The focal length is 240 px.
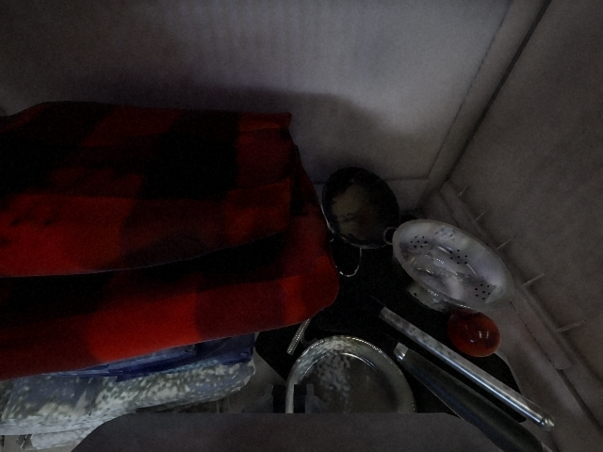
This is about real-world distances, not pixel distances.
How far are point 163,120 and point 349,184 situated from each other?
0.596 feet

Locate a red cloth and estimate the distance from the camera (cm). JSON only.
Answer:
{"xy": [81, 218], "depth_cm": 9.8}

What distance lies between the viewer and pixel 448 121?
0.814ft

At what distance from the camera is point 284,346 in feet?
0.727

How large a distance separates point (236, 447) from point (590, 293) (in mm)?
236

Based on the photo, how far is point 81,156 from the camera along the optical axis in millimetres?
121

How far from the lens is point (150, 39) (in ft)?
0.593

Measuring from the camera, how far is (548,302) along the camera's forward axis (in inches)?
7.43

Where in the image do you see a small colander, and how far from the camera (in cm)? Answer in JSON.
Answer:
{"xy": [474, 277], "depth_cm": 23.6}

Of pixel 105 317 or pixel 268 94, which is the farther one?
pixel 268 94

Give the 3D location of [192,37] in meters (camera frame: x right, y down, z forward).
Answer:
(-0.082, -0.142, 0.182)

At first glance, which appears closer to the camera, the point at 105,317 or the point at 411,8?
the point at 105,317

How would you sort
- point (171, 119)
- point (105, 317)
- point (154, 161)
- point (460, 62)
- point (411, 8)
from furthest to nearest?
point (460, 62) → point (411, 8) → point (171, 119) → point (154, 161) → point (105, 317)

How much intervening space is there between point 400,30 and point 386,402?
11.46 inches

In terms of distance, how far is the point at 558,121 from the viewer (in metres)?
0.174

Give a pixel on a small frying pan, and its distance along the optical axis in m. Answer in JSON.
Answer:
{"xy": [363, 199], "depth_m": 0.273}

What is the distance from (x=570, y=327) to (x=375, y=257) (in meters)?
0.158

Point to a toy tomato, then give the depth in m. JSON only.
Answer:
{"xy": [481, 340], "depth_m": 0.193}

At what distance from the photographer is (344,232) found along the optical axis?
0.826 ft

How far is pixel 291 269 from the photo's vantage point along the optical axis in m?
0.121

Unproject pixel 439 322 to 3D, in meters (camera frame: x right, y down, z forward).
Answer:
(0.134, 0.094, 0.236)
